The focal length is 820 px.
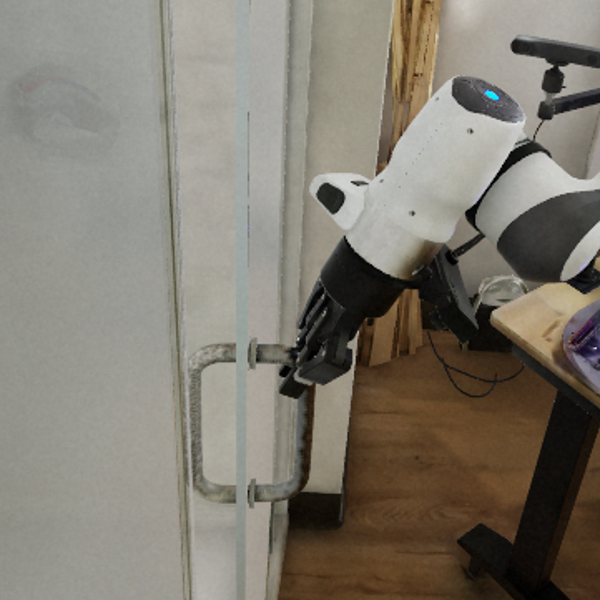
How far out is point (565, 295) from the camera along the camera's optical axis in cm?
153.9

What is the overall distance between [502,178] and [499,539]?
4.472ft

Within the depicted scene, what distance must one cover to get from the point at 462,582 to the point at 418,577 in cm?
10.5

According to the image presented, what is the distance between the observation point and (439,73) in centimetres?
216.0

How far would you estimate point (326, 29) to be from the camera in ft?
4.312

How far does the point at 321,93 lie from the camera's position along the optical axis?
1387 mm

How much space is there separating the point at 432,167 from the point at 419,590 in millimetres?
1511

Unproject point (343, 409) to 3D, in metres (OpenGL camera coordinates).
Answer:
(0.099, -0.236, -1.845)

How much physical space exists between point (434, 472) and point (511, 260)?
1.587 meters

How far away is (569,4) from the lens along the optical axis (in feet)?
6.567

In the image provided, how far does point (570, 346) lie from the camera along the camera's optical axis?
1388mm

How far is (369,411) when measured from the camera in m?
2.391

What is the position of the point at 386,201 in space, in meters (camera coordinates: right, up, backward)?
(0.073, 0.083, -0.696)

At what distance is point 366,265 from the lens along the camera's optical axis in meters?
0.728

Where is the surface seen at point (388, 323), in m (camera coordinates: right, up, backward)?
(0.264, -0.068, -2.472)

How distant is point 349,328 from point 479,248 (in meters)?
1.819

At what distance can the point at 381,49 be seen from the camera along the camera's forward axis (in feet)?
4.345

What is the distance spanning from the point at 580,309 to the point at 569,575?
2.672 feet
